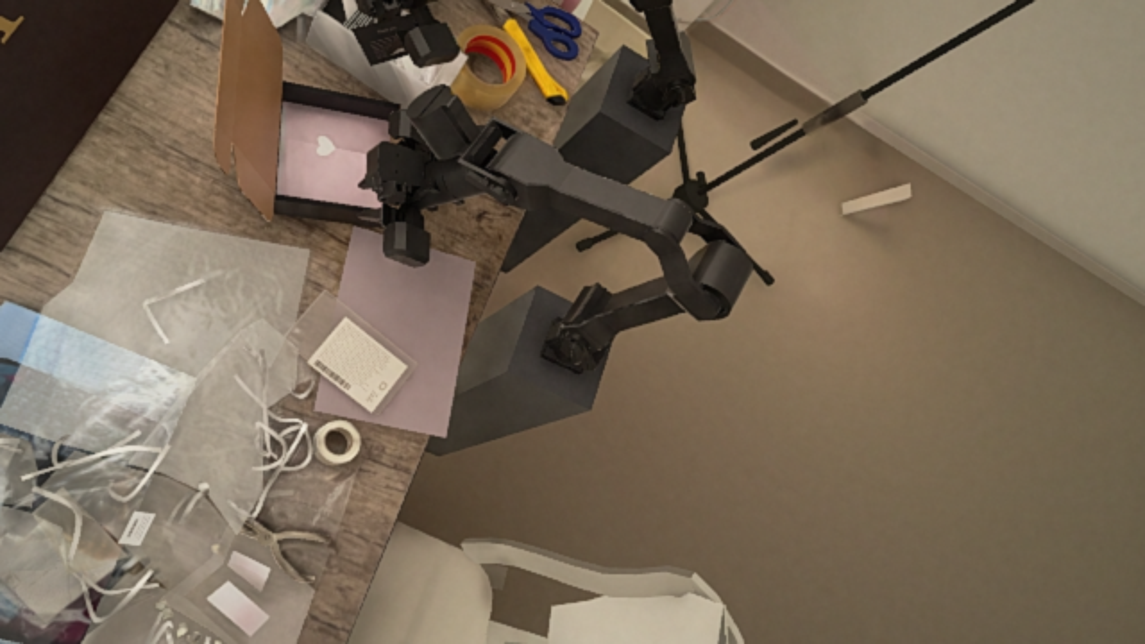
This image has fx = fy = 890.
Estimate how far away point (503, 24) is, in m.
1.355
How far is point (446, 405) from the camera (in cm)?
118.3
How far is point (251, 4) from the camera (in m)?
1.011
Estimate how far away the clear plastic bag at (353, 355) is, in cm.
111.8
